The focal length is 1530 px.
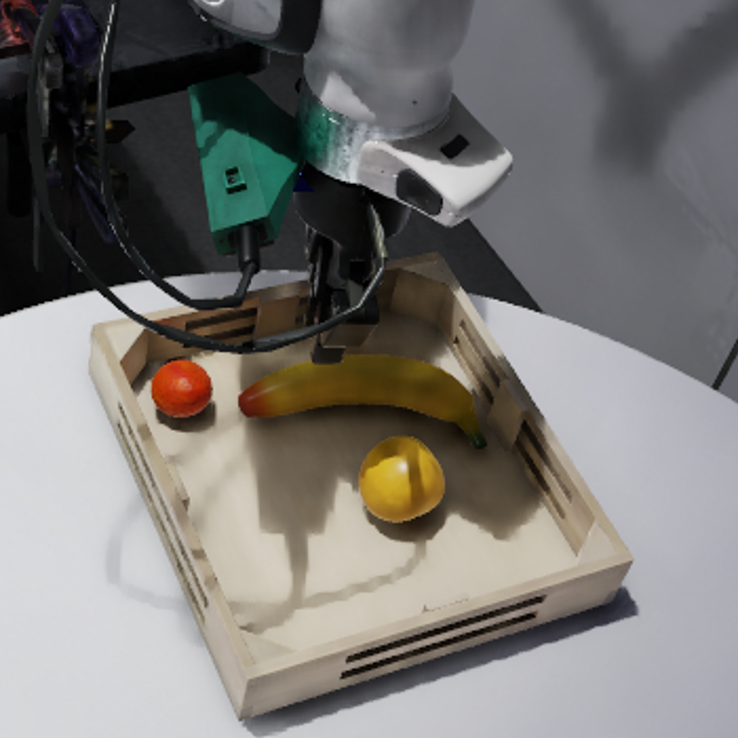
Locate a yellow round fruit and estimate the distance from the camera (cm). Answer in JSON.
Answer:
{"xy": [401, 481], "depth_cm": 103.4}

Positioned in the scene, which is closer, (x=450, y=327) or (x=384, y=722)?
(x=384, y=722)

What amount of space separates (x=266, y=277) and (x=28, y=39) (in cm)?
26.5

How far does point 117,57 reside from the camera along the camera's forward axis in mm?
1253

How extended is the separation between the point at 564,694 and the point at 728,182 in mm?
1007

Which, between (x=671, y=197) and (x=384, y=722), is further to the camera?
(x=671, y=197)

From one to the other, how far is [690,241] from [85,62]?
0.995m

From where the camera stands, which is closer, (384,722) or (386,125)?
(386,125)

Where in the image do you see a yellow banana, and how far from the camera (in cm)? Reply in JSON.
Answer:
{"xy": [287, 395], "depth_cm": 109.9}

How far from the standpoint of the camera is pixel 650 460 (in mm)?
1159

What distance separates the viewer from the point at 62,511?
103.6 centimetres

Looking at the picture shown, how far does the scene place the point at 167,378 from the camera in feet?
3.515

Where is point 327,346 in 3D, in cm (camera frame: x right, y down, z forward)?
(-2.7, -1.4, 99.9)

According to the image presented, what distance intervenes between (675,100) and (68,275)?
874 millimetres

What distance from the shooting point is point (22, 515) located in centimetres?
102.8

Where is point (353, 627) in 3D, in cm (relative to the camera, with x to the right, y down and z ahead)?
(-1.1, 17.1, 101.1)

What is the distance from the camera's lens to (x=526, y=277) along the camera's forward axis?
7.551 ft

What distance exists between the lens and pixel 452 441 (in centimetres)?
112.9

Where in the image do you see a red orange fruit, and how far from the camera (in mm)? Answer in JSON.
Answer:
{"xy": [184, 389], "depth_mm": 1066}

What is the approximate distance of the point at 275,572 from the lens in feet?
3.371
